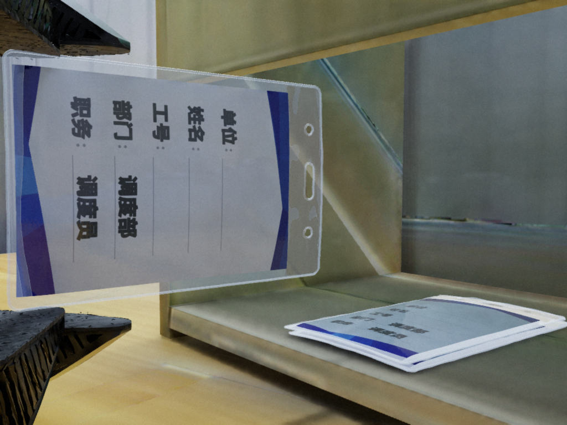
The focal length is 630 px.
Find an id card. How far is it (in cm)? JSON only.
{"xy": [237, 213], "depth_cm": 22.3}
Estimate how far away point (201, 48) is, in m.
0.320
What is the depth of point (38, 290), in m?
0.184
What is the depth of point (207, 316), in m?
0.332
